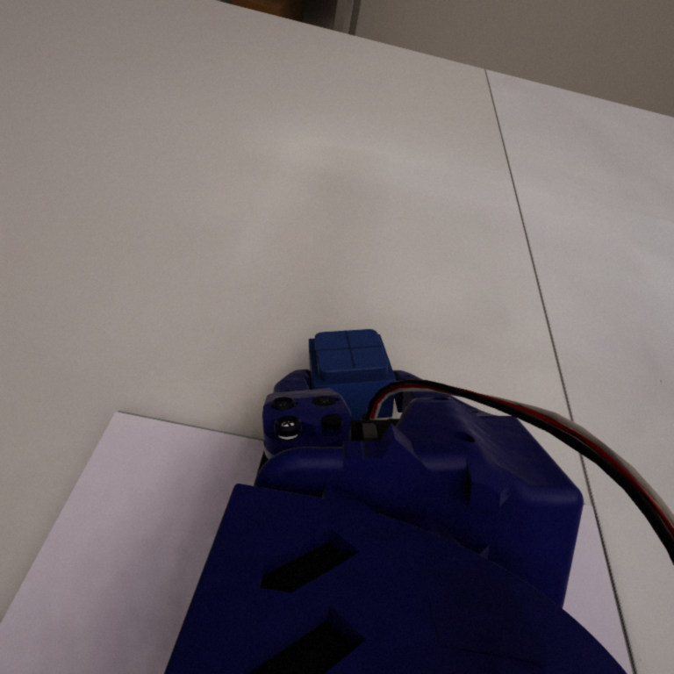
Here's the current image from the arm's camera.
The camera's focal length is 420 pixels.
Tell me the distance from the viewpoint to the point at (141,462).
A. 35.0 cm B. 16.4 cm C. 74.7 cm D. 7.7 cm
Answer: B
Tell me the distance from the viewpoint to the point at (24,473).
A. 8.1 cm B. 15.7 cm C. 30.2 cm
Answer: B
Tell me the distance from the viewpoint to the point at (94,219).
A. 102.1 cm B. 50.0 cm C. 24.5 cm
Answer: C
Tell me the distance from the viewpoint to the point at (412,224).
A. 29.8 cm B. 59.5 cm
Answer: A
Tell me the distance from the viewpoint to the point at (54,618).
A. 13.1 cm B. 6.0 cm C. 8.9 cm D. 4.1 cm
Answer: A
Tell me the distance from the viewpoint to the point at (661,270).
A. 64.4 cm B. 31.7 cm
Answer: B
